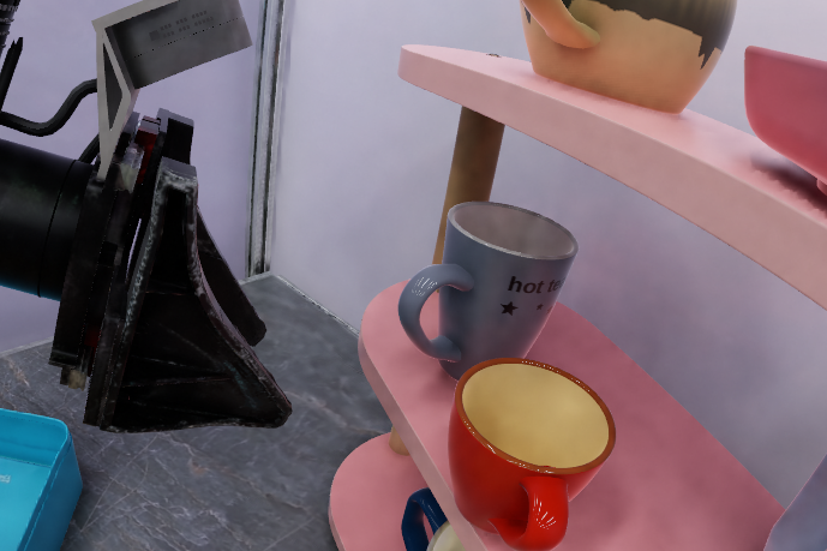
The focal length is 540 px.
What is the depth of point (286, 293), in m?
0.738
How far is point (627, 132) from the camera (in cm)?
12.5
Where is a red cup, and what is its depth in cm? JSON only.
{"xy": [541, 420], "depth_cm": 22.4}
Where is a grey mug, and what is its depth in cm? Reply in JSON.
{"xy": [515, 259], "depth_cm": 23.8}
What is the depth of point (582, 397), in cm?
20.8
